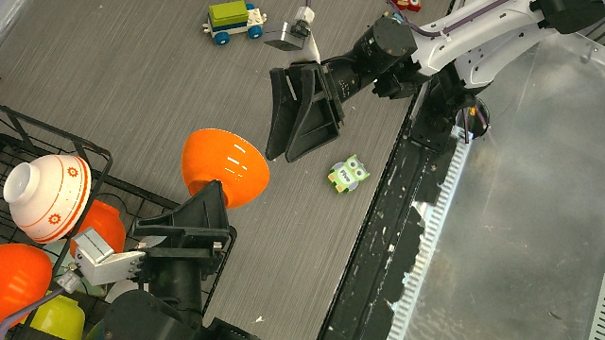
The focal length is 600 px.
Is the surface at column 47, row 33 set back farther from the camera than the orange patterned white bowl @ column 57, row 198? (yes/no) -> yes
What's the z-distance of the green toy @ column 346, row 175 from the camera? Answer in mm. Just the number. -> 1065
Tell me how far into the scene the surface at column 19, row 95 sits, measured from the camera. Answer in mm. Just the number. -> 1011
For the surface at column 185, row 307 and the surface at column 363, row 325, which is farther from the camera? -> surface at column 363, row 325
